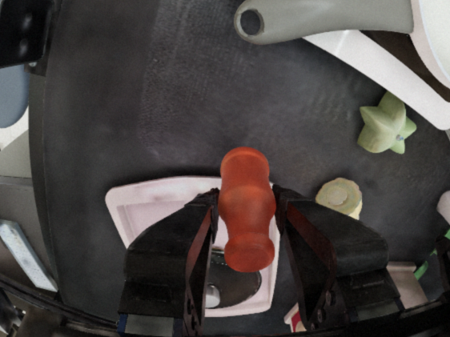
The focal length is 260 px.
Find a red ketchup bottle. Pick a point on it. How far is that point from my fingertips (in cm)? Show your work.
Where the fingertips would meet: at (245, 190), depth ≈ 14.8 cm
Red ketchup bottle: at (252, 186), depth ≈ 12.3 cm
Ahead = object depth - fingertip depth = 12.3 - 14.8 = -2.5 cm
Right of the fingertips ≈ 0.3 cm
Down from the fingertips ≈ -0.4 cm
Straight-line distance = √(ahead² + right² + down²) = √((-2.5)² + 0.3² + (-0.4)²) = 2.5 cm
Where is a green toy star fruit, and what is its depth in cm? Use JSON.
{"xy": [386, 130], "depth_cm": 16.2}
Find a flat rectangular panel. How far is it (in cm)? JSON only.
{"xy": [23, 258], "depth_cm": 61.9}
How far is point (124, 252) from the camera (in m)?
0.253
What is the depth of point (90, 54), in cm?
14.9
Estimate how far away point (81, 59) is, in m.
0.150
